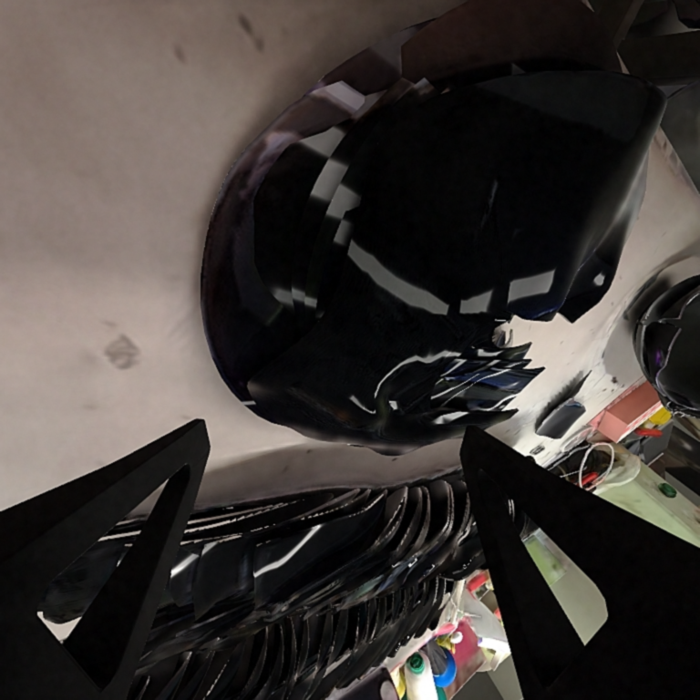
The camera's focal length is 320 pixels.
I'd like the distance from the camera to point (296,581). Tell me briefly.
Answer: Relative to the camera, point (296,581) sits at a depth of 8.9 inches.
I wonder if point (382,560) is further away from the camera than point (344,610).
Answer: no
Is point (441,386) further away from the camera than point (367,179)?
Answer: yes
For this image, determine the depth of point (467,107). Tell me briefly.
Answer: Point (467,107) appears at a camera distance of 4.1 inches.
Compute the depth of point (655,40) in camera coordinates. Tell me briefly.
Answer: Point (655,40) lies at roughly 29.5 inches from the camera.
